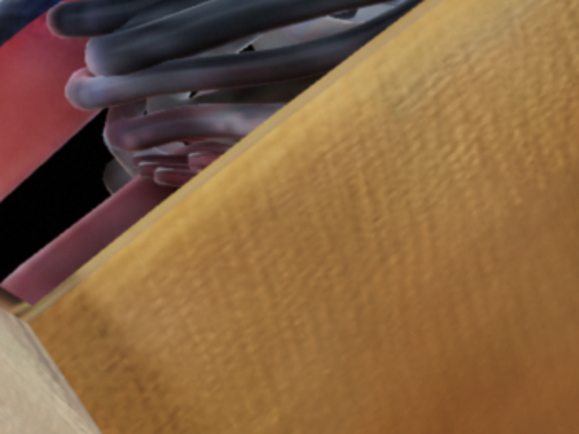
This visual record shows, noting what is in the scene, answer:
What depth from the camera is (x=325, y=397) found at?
271mm

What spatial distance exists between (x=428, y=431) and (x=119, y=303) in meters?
0.048

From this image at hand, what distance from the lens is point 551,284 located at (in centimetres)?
28.4

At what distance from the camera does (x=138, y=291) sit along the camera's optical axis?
0.832 ft

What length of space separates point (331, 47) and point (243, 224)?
0.138ft

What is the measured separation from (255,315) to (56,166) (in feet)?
0.308

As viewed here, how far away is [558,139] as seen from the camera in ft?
0.912

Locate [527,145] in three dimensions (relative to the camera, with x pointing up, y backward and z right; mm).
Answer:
(8, -276, 28)

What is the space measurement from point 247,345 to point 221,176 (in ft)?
0.068

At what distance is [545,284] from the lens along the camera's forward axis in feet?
0.930

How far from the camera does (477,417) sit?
28.4cm

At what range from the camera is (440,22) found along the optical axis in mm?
265

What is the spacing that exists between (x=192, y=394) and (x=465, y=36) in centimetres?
5.2

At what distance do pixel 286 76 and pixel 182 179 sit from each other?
0.065 feet

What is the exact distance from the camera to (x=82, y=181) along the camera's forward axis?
0.352 meters

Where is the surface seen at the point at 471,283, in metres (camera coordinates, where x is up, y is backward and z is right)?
(-0.008, -0.277, 0.022)

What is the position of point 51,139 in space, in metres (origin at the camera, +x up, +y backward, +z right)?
(0.012, -0.346, -0.035)

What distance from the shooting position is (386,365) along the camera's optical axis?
27.4cm
